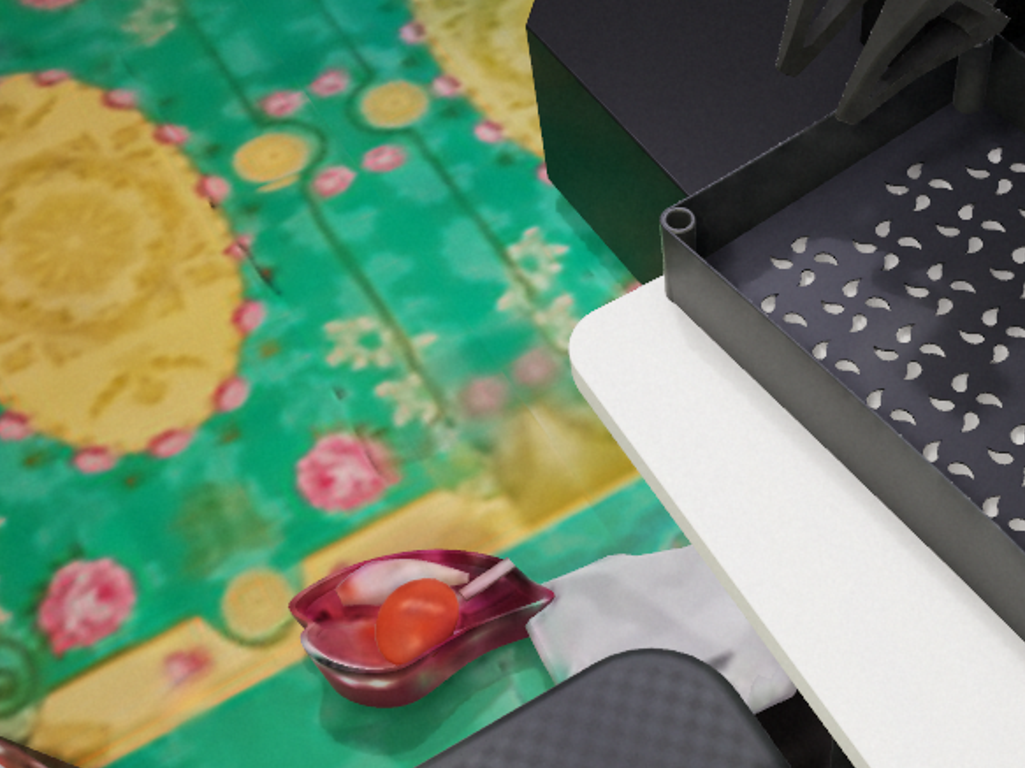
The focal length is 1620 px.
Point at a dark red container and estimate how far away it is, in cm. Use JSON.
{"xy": [421, 617], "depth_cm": 131.1}
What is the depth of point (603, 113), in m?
1.426
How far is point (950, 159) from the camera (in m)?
0.763
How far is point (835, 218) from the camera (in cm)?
74.3
